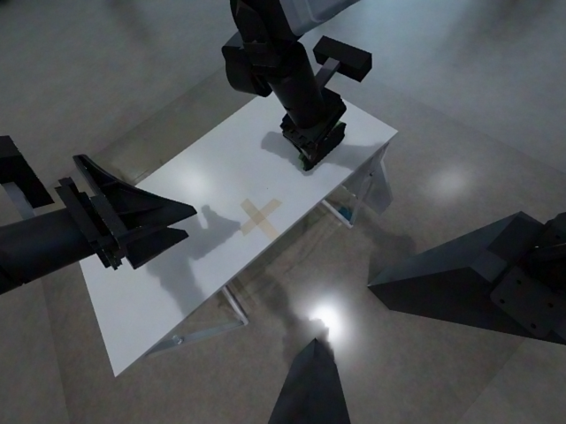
Depth comparison of pixel (511, 382) and pixel (332, 72): the farther is pixel (511, 382).
Out of pixel (407, 187) and pixel (167, 234), the one further from the camera is pixel (407, 187).
Seen from the camera, pixel (454, 143) lies at a depth of 126 cm.
